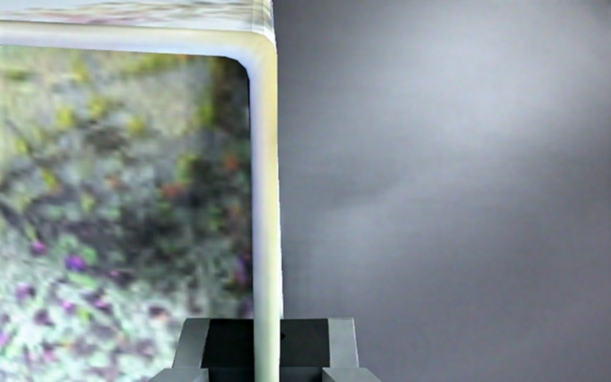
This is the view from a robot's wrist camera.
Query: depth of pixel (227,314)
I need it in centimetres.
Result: 15.3 cm
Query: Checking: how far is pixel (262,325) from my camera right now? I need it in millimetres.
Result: 106 mm
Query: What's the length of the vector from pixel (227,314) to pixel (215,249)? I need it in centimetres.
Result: 1.6 cm
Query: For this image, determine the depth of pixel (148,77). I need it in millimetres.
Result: 132 mm
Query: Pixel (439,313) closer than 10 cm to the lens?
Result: no
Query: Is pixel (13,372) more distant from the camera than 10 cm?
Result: yes
